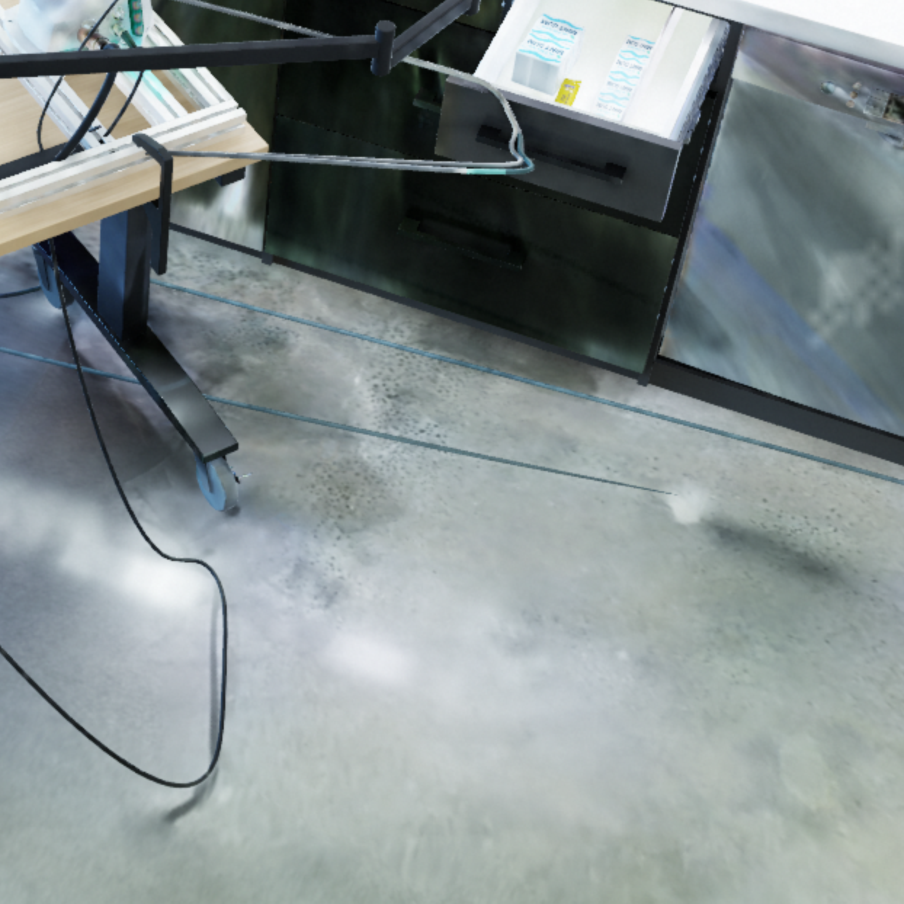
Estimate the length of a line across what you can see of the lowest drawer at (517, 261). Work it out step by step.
True span ≈ 71.1 cm
Endpoints: (270, 187), (661, 304)
Span in pixels = √((661 - 270)² + (304 - 187)²) = 408 px
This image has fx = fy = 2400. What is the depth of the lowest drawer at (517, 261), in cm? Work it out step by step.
Depth = focal length · true span / span in pixels = 2400 · 71.1 / 408 = 418.2 cm
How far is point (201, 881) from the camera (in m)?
3.50
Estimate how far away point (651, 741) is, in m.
3.72
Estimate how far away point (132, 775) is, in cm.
362.2
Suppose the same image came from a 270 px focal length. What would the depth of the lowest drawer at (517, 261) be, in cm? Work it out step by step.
Depth = focal length · true span / span in pixels = 270 · 71.1 / 408 = 47.1 cm
